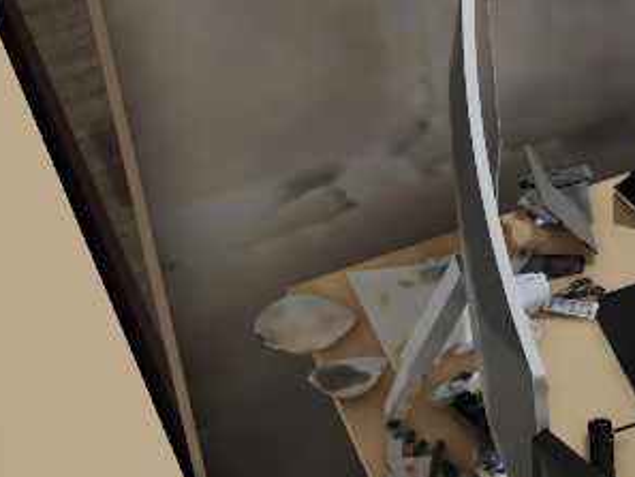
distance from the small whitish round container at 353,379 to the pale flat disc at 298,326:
0.5 feet.
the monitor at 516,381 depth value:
12.2 feet.
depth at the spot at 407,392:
13.6 feet.
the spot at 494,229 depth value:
12.3 feet.
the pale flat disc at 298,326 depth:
14.2 feet.
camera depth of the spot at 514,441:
12.6 feet.
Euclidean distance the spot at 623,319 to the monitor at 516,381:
2.0 feet.
